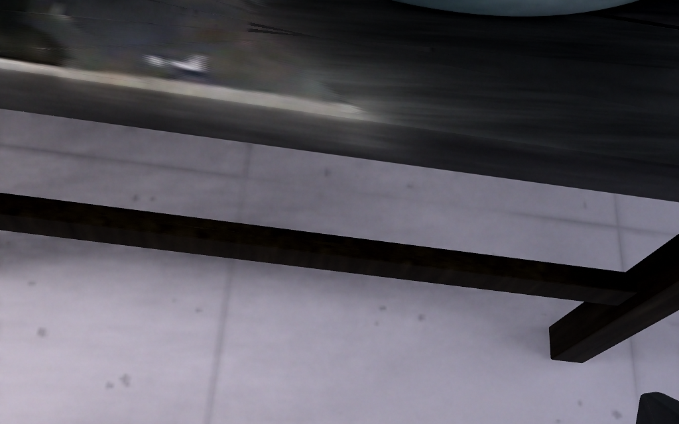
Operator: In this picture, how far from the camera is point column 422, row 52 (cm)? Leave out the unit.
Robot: 33.9
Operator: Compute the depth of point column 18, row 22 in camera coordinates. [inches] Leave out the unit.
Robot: 12.4
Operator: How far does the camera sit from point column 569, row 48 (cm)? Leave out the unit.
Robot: 35.4
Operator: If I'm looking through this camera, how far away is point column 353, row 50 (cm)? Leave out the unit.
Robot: 33.4
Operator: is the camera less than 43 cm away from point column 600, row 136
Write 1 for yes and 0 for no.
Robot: 1
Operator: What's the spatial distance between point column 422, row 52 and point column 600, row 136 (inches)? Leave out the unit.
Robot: 3.6
